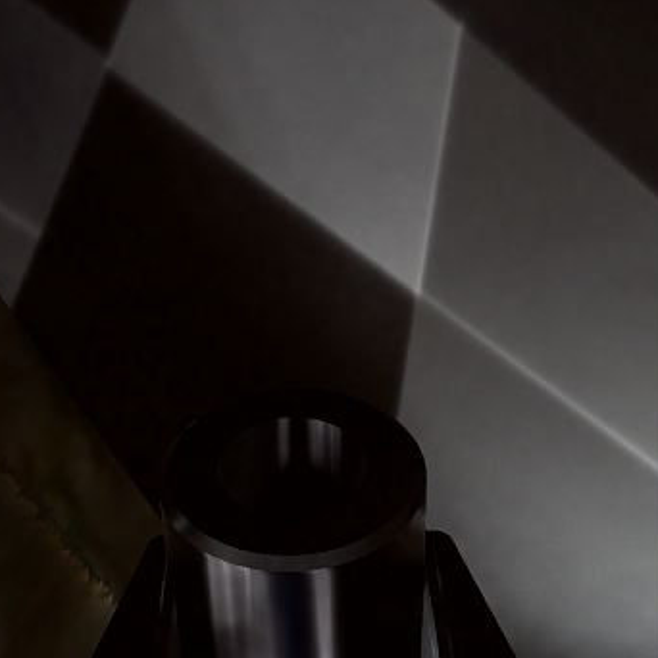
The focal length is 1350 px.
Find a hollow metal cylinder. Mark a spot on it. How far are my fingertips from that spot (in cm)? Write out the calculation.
Where the fingertips would meet: at (299, 547), depth ≈ 9.0 cm
Hollow metal cylinder: at (335, 593), depth ≈ 7.3 cm
Forward = object depth - fingertip depth = 7.3 - 9.0 = -1.7 cm
Right of the fingertips ≈ 0.2 cm
Down from the fingertips ≈ -0.1 cm
Distance = √(forward² + right² + down²) = √((-1.7)² + 0.2² + (-0.1)²) = 1.7 cm
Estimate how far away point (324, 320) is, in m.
0.157
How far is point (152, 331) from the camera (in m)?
0.165
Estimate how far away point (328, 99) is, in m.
0.131
